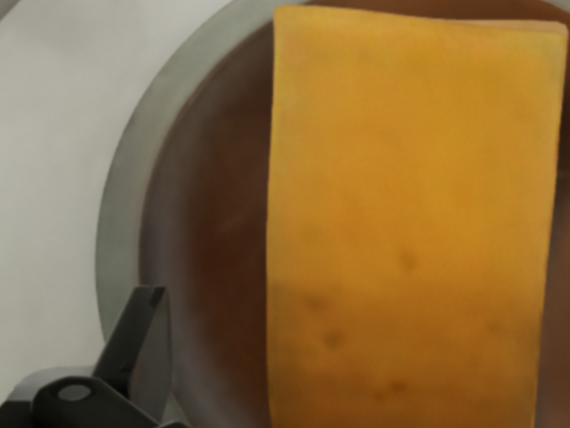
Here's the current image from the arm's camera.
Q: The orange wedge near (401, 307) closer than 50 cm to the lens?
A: yes
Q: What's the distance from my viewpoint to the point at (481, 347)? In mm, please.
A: 206 mm
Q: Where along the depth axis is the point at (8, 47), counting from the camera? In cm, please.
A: 28.6 cm
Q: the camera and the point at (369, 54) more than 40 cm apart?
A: no
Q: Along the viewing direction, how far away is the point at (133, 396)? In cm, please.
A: 17.4 cm
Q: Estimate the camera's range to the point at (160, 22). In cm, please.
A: 28.5 cm
